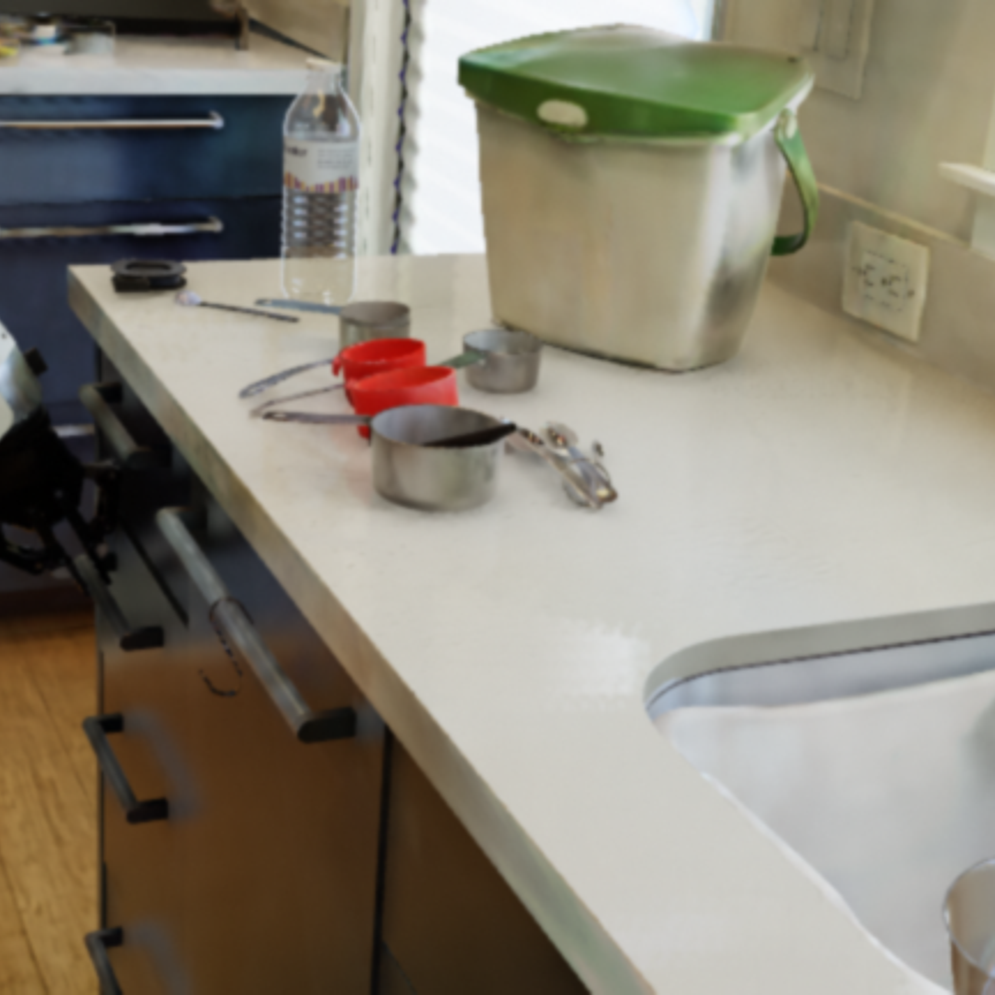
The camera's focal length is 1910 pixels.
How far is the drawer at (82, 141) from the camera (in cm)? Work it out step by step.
Actual span ≈ 15.4 cm
Opposite edges: (82, 95), (82, 202)
Span in the image = 202 − 95 = 107 px
Distance from the camera = focal length × actual span / span in the image = 1910 × 15.4 / 107 = 274.9 cm
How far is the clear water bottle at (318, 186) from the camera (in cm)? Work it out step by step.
Actual span ≈ 6.2 cm
Opposite edges: (283, 186), (359, 188)
Span in the image = √((359 − 283)² + (188 − 186)²) = 76 px
Distance from the camera = focal length × actual span / span in the image = 1910 × 6.2 / 76 = 155.8 cm
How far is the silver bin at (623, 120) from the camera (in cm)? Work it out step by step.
Actual span ≈ 27.2 cm
Opposite edges: (481, 205), (817, 192)
Span in the image = √((817 − 481)² + (205 − 192)²) = 336 px
Distance from the camera = focal length × actual span / span in the image = 1910 × 27.2 / 336 = 154.6 cm
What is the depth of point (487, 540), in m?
1.155
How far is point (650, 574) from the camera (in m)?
1.124
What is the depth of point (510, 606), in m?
1.066
